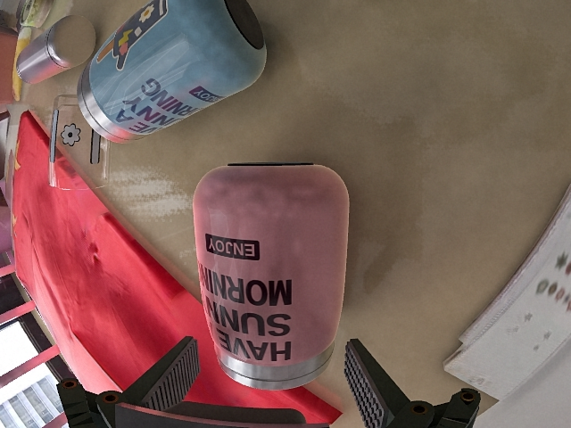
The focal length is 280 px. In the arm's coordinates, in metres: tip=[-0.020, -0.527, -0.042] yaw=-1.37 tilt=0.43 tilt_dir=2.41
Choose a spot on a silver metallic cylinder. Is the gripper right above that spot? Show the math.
Silver metallic cylinder: at (70, 46)
Where the gripper would land: (297, 310)
Error right in the picture ≈ -0.249 m
Error up in the picture ≈ 0.250 m
Picture right, in the arm's axes = (cos(yaw), sin(yaw)) = (cos(-1.37), sin(-1.37)) = (0.199, -0.980)
Picture up, in the arm's axes = (-sin(yaw), cos(yaw)) = (0.980, 0.199)
Move = error right × picture right + error up × picture up = -0.249 × (0.199, -0.980) + 0.250 × (0.980, 0.199) = (0.195, 0.294) m
New position = tip + move = (-0.020, -0.527) + (0.195, 0.294) = (0.175, -0.233) m
Distance to move = √(0.195² + 0.294²) = 0.353 m
Lined up (within 0.02 m)? 0.353 ≥ 0.02, so no
